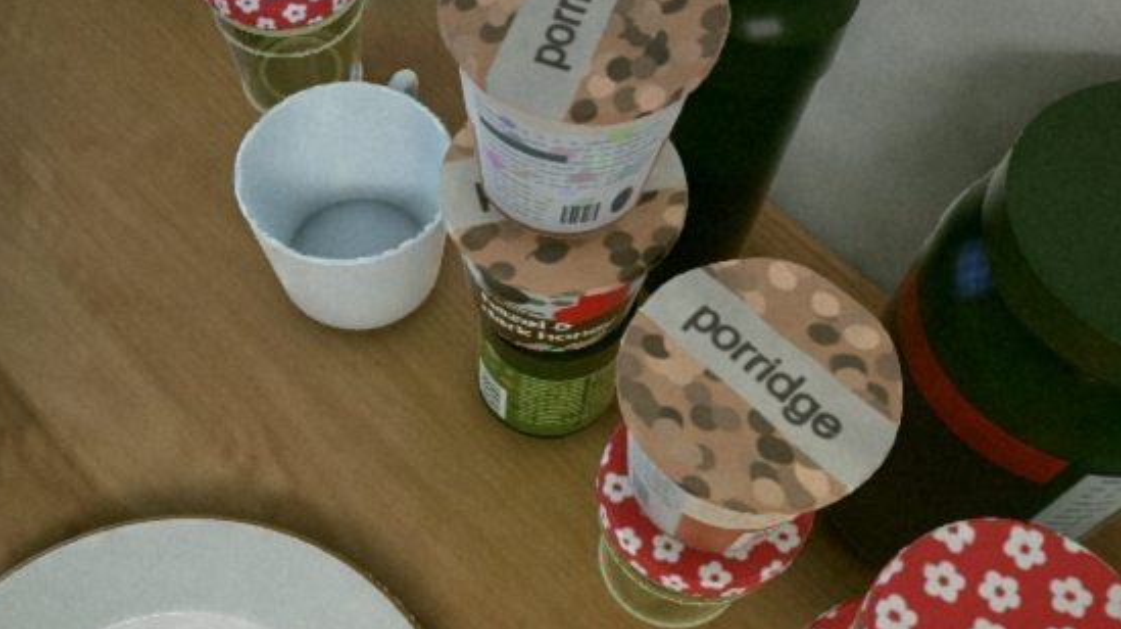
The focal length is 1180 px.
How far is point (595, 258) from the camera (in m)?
0.422
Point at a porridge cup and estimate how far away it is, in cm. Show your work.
Pixel: (576, 280)
Edge pixels: (447, 232), (669, 250)
Size in the image = √((669 - 447)² + (250 - 232)²) = 223 px
Real size ≈ 8.0 cm
Depth = focal length × real size / size in the image = 1180 × 8.0 / 223 = 42.3 cm
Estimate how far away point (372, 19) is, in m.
0.658
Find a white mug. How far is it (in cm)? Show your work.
Pixel: (309, 156)
Edge pixels: (304, 89), (414, 310)
Size in the image = √((414 - 304)² + (310 - 89)²) = 247 px
Real size ≈ 11.2 cm
Depth = focal length × real size / size in the image = 1180 × 11.2 / 247 = 53.5 cm
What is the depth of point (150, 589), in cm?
50.3
